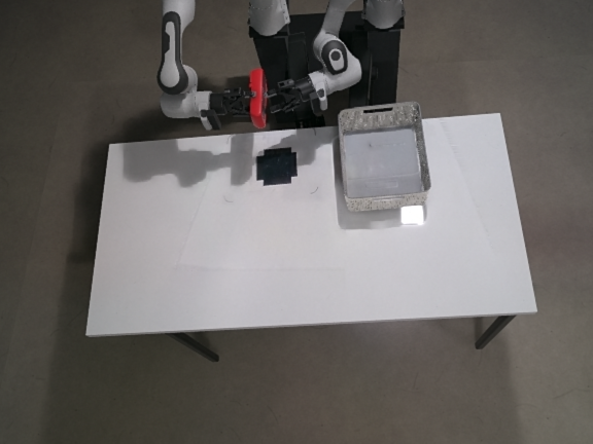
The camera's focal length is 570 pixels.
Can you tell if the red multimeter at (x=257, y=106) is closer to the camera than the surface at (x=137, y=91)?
Yes
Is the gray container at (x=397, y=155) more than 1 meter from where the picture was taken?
Yes
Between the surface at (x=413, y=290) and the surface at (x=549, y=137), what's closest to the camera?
surface at (x=413, y=290)
